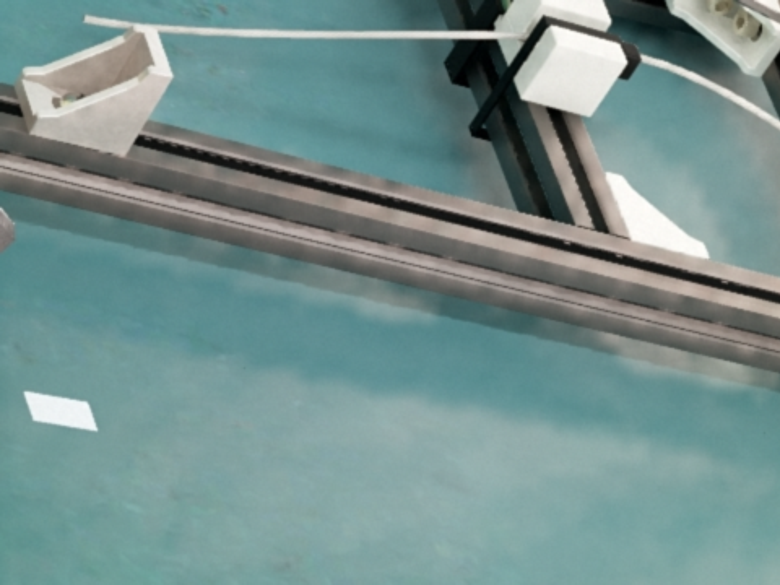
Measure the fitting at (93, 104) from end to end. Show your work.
True span: about 3.9 cm
Edge pixels: (27, 130), (172, 73)
Span in the image = sqrt((172 - 27)^2 + (130 - 73)^2) = 156 px
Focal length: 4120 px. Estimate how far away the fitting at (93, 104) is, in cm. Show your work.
Distance = focal length * true span / span in the image = 4120 * 3.9 / 156 = 103.0 cm
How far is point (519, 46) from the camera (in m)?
1.193
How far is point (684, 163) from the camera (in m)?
1.290
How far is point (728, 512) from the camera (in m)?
1.155
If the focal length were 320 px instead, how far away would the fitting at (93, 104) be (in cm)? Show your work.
Distance = focal length * true span / span in the image = 320 * 3.9 / 156 = 8.0 cm
